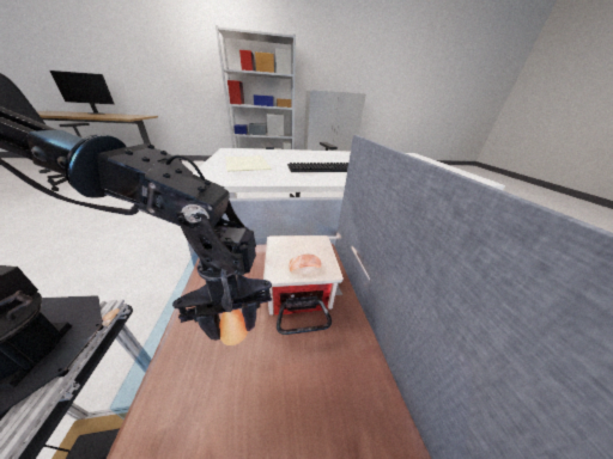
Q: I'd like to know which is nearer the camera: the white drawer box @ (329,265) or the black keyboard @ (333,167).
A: The white drawer box.
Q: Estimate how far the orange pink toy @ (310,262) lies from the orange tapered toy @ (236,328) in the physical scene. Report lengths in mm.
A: Roughly 158 millimeters.
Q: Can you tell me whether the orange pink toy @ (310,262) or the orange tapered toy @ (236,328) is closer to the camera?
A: The orange tapered toy.
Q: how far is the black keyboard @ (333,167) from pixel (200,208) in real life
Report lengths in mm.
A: Roughly 942 millimeters.
